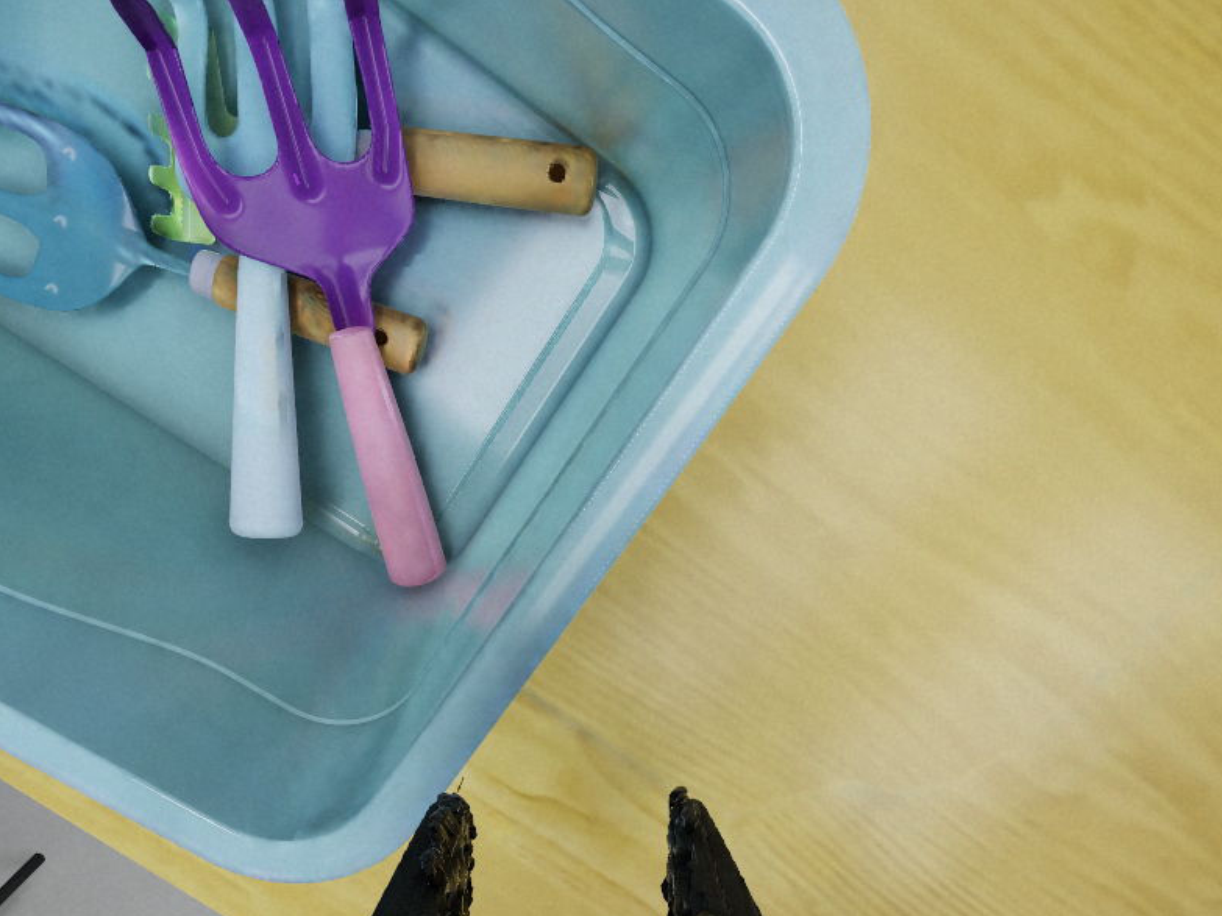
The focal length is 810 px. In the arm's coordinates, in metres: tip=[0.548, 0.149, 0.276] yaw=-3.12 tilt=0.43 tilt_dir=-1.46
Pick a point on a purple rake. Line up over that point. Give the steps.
Purple rake: at (319, 214)
Where the gripper would land: (592, 486)
Error right in the picture ≈ -0.096 m
Error up in the picture ≈ 0.104 m
Picture right, in the arm's axes = (cos(yaw), sin(yaw)) = (cos(-3.12), sin(-3.12)) = (-1.000, -0.022)
Picture up, in the arm's axes = (-sin(yaw), cos(yaw)) = (0.022, -1.000)
Move = error right * picture right + error up * picture up = -0.096 * (-1.000, -0.022) + 0.104 * (0.022, -1.000) = (0.098, -0.102) m
Target = tip + move = (0.548, 0.149) + (0.098, -0.102) = (0.646, 0.047) m
Distance to move = sqrt(0.098^2 + (-0.102)^2) = 0.141 m
Already lined up (within 0.02 m)? 0.141 >= 0.02, so no
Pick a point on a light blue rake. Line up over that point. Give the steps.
Light blue rake: at (273, 414)
Where the gripper would land: (592, 486)
Error right in the picture ≈ -0.113 m
Error up in the picture ≈ 0.037 m
Picture right, in the arm's axes = (cos(yaw), sin(yaw)) = (cos(-3.12), sin(-3.12)) = (-1.000, -0.022)
Picture up, in the arm's axes = (-sin(yaw), cos(yaw)) = (0.022, -1.000)
Move = error right * picture right + error up * picture up = -0.113 * (-1.000, -0.022) + 0.037 * (0.022, -1.000) = (0.114, -0.035) m
Target = tip + move = (0.548, 0.149) + (0.114, -0.035) = (0.662, 0.114) m
Distance to move = sqrt(0.114^2 + (-0.035)^2) = 0.119 m
Already lined up (within 0.02 m)? 0.119 >= 0.02, so no
